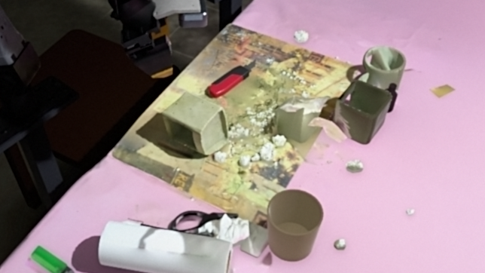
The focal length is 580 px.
Which one is closer up, the white paper towel roll or the red utility knife?
white paper towel roll
Does a 6.8 inches opening suffice to grasp the brown cup at x=286, y=224 across its width?
Yes.
Let me know the depth of the brown cup at x=286, y=224. Measure in inches. Round it.
37
Edge to edge, how wide is the grey-green square container at x=200, y=133? Measure in inches. Round it.
5
How long would a straight line from the red utility knife at x=236, y=75 to the brown cup at x=286, y=224 be? Measure in inches. Round it.
14
How long is the brown cup at x=286, y=224 in reality? Measure in inches. Round it.
4
